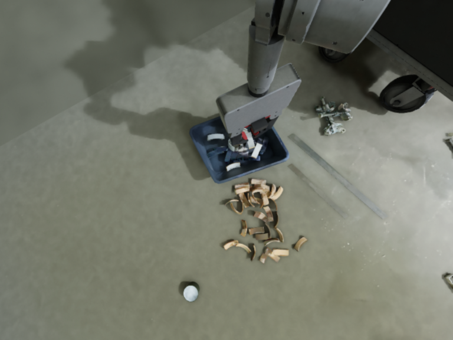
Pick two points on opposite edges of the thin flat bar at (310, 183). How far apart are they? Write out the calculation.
Actual size ≈ 30.9 cm
Edge pixels: (289, 164), (346, 217)
Size in pixels = √((346 - 289)² + (217 - 164)²) = 78 px
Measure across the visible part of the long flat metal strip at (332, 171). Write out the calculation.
Actual size ≈ 50.2 cm
Edge pixels: (290, 134), (385, 217)
Size in pixels = √((385 - 290)² + (217 - 134)²) = 126 px
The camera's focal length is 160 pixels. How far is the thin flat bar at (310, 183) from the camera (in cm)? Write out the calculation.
Depth = focal length × actual size / size in pixels = 160 × 30.9 / 78 = 63.4 cm
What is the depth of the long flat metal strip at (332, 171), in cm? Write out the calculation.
Depth = focal length × actual size / size in pixels = 160 × 50.2 / 126 = 63.7 cm
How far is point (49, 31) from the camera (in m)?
0.845
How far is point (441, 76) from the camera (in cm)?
42.3
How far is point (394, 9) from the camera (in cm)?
40.1
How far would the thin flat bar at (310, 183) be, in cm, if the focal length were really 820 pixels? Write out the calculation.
Depth = focal length × actual size / size in pixels = 820 × 30.9 / 78 = 324.8 cm
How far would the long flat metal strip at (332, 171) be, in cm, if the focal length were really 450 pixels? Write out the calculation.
Depth = focal length × actual size / size in pixels = 450 × 50.2 / 126 = 179.3 cm
